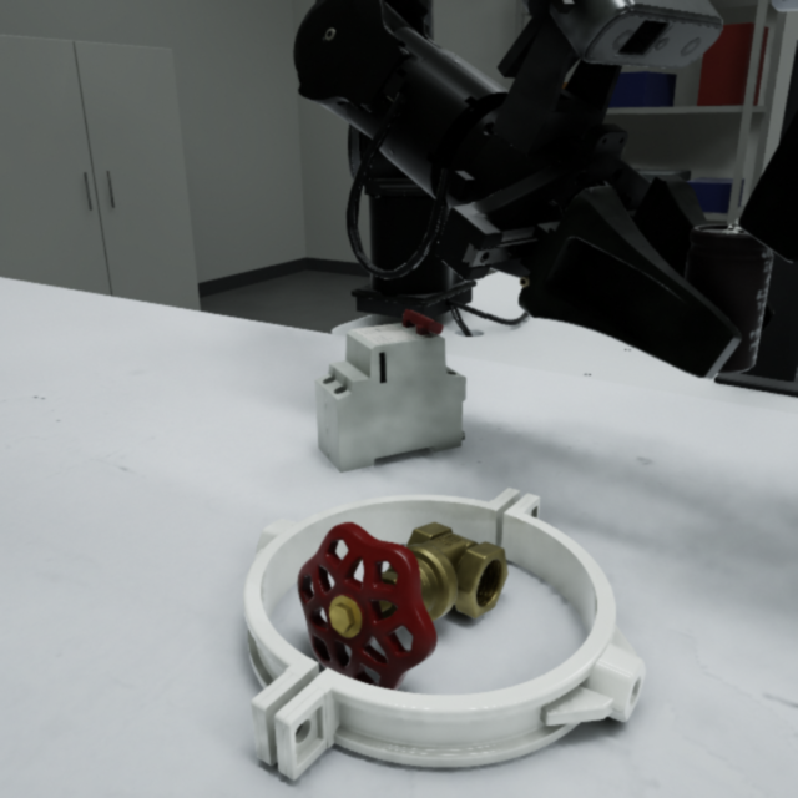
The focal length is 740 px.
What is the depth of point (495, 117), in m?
0.31
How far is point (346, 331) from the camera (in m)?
0.64
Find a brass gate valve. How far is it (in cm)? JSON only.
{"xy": [442, 559], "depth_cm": 24.6}
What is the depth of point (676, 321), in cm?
26.3
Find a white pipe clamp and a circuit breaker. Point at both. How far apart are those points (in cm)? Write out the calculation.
White pipe clamp: at (560, 692), depth ≈ 20.2 cm
Circuit breaker: at (397, 362), depth ≈ 36.4 cm
Difference across the image ≈ 10.8 cm
Depth difference = 36.4 - 20.2 = 16.2 cm
Total distance = sqrt(difference across the image^2 + depth difference^2) = sqrt(10.8^2 + 16.2^2) = 19.5 cm
